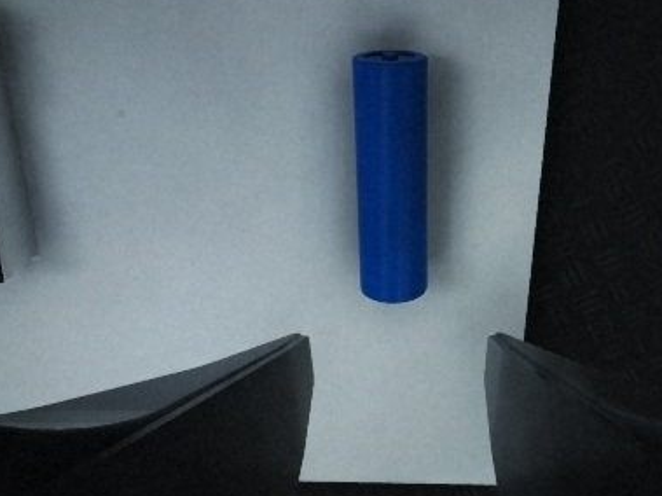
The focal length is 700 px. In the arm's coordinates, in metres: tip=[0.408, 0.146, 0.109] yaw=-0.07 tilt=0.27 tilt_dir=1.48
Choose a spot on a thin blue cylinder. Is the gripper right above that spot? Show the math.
Thin blue cylinder: pixel (386, 154)
Where the gripper would land: (400, 281)
Gap right in the picture ≈ -0.002 m
Gap up in the picture ≈ 0.027 m
Picture right, in the arm's axes = (cos(yaw), sin(yaw)) = (cos(-0.07), sin(-0.07)) = (0.998, -0.070)
Picture up, in the arm's axes = (-sin(yaw), cos(yaw)) = (0.070, 0.998)
Move = gap right * picture right + gap up * picture up = -0.002 * (0.998, -0.070) + 0.027 * (0.070, 0.998) = (0.000, 0.027) m
Target = tip + move = (0.408, 0.146) + (0.000, 0.027) = (0.408, 0.173) m
Distance to move = sqrt(0.000^2 + 0.027^2) = 0.027 m
Lined up (within 0.02 m)? 0.027 >= 0.02, so no
